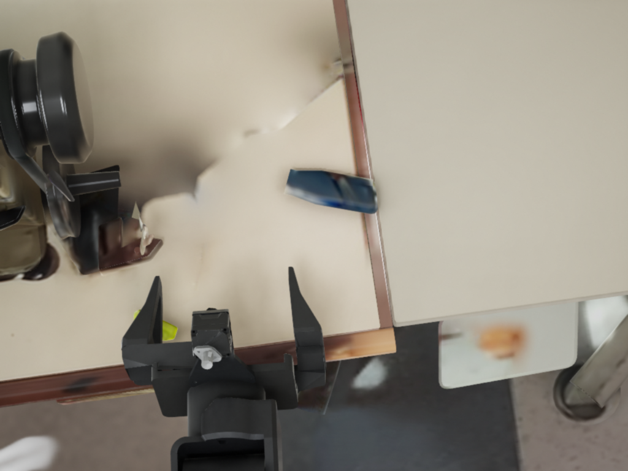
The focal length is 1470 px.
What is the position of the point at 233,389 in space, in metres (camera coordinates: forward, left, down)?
(1.050, 0.057, 0.109)

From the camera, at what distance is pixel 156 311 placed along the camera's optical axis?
3.694ft

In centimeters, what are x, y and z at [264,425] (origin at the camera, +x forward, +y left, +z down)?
(103.2, 3.5, 13.3)

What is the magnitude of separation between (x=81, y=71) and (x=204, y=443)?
272mm

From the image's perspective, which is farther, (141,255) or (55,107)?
(141,255)

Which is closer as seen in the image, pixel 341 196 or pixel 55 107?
pixel 55 107

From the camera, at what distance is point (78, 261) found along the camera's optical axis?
1170mm

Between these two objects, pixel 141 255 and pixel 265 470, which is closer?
pixel 265 470

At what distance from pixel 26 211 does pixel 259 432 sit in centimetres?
25.5

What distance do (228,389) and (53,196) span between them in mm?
194

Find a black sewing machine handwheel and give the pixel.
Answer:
(56, 104)

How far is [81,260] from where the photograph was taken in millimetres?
1171

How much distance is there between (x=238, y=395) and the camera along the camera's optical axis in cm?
104.8

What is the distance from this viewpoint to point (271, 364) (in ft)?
3.453

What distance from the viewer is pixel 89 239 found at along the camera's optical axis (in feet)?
3.849

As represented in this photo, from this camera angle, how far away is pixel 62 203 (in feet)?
3.567

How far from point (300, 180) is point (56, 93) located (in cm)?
25.7

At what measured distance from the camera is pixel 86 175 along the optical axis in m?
1.118
